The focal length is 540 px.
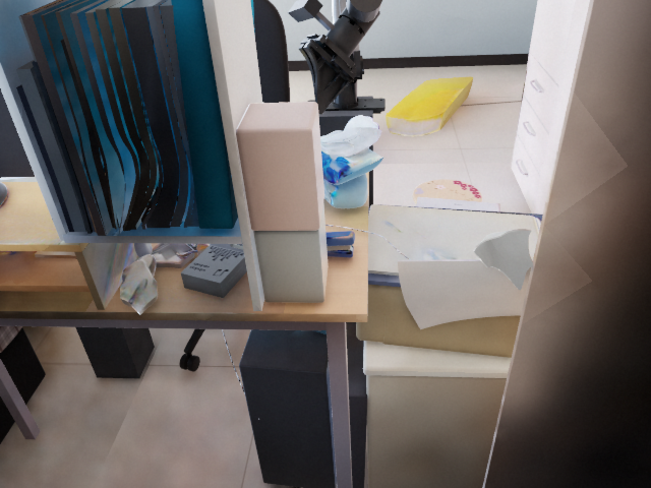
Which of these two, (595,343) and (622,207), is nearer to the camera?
(622,207)

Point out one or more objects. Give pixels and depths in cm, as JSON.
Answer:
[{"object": "crumpled bag", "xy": [144, 296], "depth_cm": 83.6}, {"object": "tall rectangular box", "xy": [280, 239], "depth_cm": 76.3}]

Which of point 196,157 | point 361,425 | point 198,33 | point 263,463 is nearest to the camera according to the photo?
point 198,33

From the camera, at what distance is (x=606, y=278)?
2.565 feet

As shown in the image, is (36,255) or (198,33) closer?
(198,33)

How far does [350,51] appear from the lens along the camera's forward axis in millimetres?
965

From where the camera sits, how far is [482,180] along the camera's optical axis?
8.705 feet

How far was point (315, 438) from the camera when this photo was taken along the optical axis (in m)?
1.226

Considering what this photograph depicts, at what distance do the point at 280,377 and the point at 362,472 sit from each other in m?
0.304

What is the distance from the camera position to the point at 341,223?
102.2 cm

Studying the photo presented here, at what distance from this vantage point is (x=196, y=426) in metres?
1.538

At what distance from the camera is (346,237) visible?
0.883 meters

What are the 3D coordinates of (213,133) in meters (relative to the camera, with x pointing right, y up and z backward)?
(-0.141, 0.139, -0.680)

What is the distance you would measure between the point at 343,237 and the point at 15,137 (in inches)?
20.21

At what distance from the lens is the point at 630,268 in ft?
2.523

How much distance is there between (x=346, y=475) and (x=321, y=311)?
1.449ft

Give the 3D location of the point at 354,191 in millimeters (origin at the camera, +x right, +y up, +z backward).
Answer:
(55, 99, -1026)

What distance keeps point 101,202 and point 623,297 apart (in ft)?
2.504
